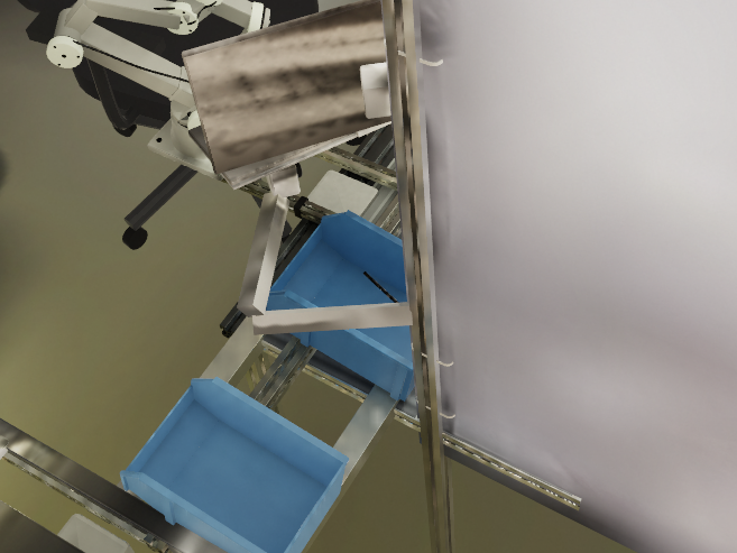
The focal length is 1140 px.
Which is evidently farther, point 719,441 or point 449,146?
point 719,441

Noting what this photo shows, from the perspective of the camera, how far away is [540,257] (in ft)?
3.59

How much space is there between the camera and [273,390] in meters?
1.53

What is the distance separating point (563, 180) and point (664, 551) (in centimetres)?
65.0

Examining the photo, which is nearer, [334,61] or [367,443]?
[334,61]

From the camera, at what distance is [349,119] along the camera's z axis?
114.8cm

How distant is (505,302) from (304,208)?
59.5cm

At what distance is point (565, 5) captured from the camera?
833 mm

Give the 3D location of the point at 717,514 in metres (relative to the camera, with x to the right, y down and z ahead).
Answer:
(0.393, 0.268, 1.287)

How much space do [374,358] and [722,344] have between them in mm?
548

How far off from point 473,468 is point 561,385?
1.108ft

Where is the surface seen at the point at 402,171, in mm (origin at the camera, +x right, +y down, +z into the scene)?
(32, -100, 1084)

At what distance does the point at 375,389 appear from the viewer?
1.55 m

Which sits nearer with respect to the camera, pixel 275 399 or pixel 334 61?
pixel 334 61

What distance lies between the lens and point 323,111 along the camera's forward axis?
1125 millimetres

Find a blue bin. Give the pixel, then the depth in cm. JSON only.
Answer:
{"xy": [243, 446], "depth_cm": 148.4}

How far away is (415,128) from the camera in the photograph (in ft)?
3.35

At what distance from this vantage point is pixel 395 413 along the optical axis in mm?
1547
